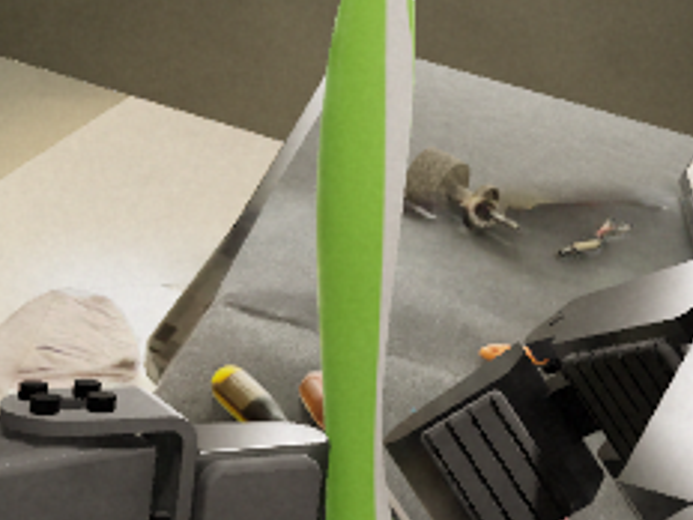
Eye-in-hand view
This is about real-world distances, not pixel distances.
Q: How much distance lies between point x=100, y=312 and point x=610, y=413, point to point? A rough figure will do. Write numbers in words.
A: One hundred ninety-eight centimetres.
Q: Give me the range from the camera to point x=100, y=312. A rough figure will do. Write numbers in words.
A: Two hundred two centimetres.
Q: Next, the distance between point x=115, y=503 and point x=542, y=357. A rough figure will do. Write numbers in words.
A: Six centimetres.
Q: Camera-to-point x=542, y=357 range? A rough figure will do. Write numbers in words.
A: Fourteen centimetres.
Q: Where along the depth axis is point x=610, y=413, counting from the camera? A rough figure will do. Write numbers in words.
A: Twelve centimetres.
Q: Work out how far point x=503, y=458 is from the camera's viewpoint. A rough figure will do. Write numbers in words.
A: Fourteen centimetres.
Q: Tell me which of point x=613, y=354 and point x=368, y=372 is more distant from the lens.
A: Point x=368, y=372.
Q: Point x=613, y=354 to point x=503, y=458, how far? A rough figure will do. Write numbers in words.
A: Three centimetres.
